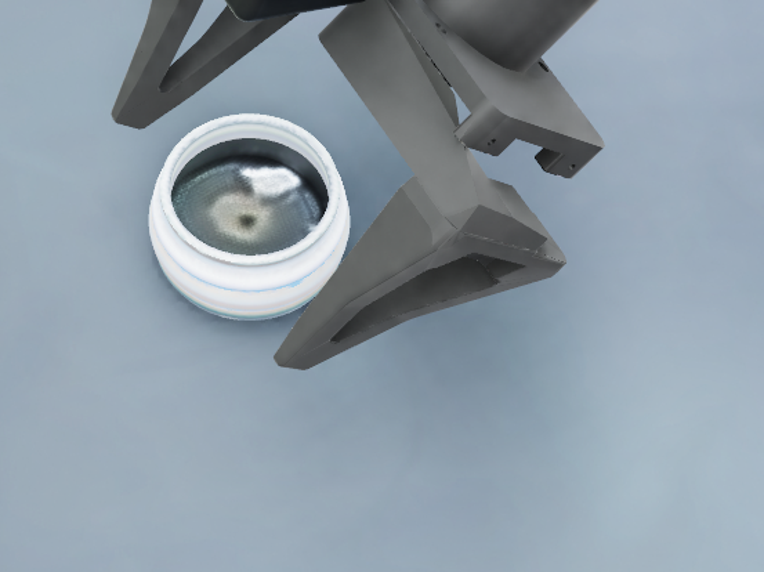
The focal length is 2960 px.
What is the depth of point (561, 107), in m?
0.804
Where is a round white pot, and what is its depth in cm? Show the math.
Location: (220, 235)
Edges: (249, 115), (249, 320)
Span in pixels = 320 - 115 = 205 px
True span ≈ 6.6 cm
Depth = focal length * true span / span in pixels = 2960 * 6.6 / 205 = 95.3 cm
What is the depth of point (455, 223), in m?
0.756
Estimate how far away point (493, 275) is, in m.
0.801
